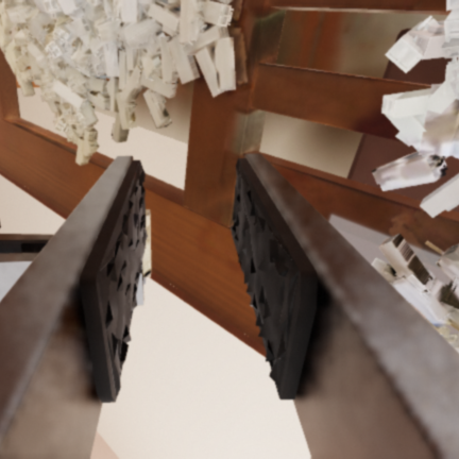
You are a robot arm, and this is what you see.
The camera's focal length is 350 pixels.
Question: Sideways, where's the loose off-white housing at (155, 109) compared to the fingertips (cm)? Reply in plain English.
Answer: The lateral move that lines the hand up with the loose off-white housing at (155, 109) is 2.1 cm left.

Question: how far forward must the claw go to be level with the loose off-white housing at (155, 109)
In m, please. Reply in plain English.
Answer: To be level with the loose off-white housing at (155, 109), the gripper must still advance 0.187 m.

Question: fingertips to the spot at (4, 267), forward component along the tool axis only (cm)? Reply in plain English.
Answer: Counting only the direction the gripper points, the spot at (4, 267) is ahead of the jaw tips by 2.9 cm.

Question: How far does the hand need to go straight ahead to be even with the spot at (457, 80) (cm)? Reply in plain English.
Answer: Measured along the approach axis, the fingertips are short of the spot at (457, 80) by 5.5 cm.

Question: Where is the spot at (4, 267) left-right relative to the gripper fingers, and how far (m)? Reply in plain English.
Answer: Centering the tool tip on the spot at (4, 267) calls for a sideways translation of 0.070 m left.

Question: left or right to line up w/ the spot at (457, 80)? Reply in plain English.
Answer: To reach the spot at (457, 80), the hand has to go right.

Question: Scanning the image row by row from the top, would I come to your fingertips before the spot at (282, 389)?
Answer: Yes.

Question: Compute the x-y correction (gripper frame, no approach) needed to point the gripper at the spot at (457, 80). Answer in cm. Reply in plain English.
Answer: Aligning the claw with the spot at (457, 80) in the gripper's own frame takes 10.0 cm right and 2.5 cm up.

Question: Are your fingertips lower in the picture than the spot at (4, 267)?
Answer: No.

